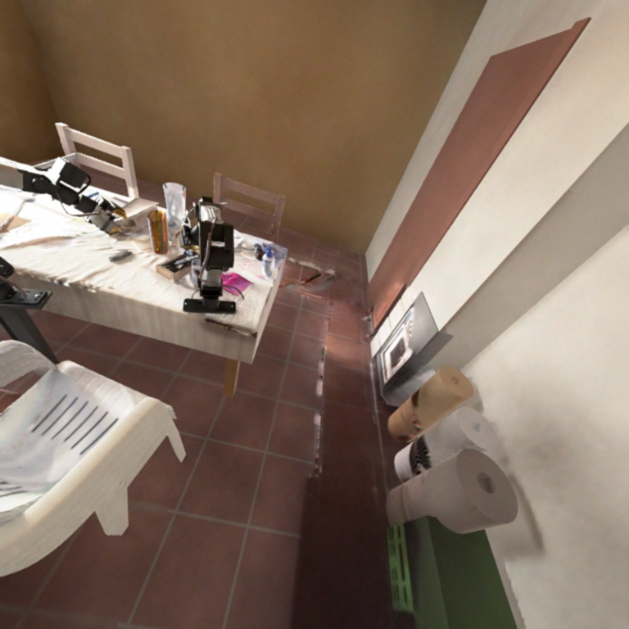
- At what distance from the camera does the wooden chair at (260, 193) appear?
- Approx. 1679 mm
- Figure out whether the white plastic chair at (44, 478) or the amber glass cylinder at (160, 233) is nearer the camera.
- The white plastic chair
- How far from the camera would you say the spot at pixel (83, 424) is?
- Approx. 840 mm
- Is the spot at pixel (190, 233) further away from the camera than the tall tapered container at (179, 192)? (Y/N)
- N
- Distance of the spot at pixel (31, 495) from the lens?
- Approx. 606 mm
